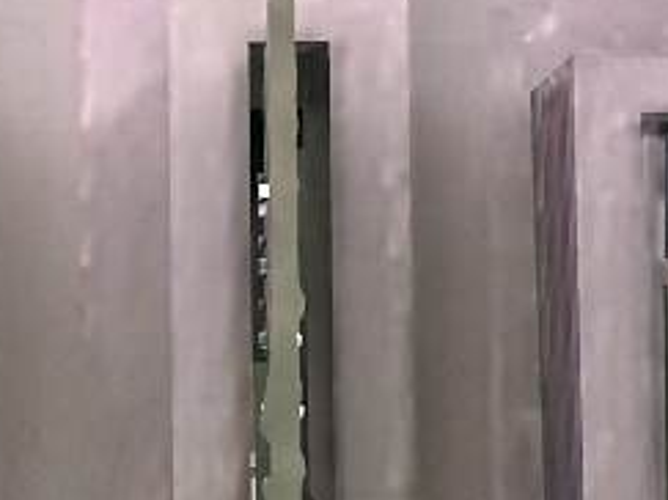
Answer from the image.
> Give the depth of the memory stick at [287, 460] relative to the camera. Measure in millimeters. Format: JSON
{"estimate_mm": 66}
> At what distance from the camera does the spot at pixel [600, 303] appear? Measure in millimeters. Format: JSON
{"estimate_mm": 102}
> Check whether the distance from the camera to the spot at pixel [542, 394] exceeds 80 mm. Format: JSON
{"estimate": true}
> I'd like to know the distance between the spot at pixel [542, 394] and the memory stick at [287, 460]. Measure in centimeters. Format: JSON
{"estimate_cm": 5.1}
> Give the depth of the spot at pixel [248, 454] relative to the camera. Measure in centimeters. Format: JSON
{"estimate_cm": 8.8}
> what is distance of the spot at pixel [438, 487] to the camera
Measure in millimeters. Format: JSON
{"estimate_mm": 113}
